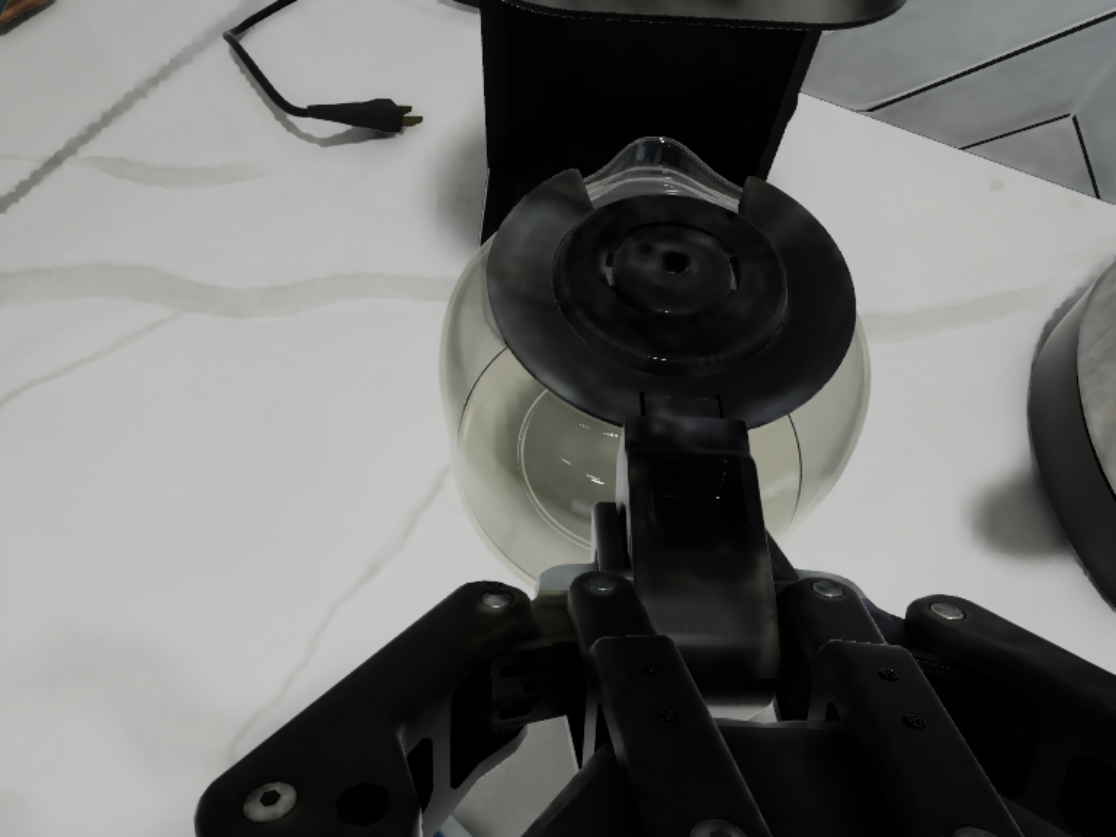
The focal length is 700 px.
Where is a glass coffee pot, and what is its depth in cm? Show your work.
Location: (644, 388)
Opposite edges: (438, 345), (839, 476)
Apparent size = sqrt((839 - 438)^2 + (476 - 345)^2) = 422 px
True size: about 10.8 cm
Distance from the camera = focal length * true size / apparent size = 700 * 10.8 / 422 = 17.9 cm
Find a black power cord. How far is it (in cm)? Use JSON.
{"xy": [388, 116], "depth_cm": 41.9}
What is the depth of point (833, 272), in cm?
18.3
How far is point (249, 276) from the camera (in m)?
0.368
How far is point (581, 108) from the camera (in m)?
0.357
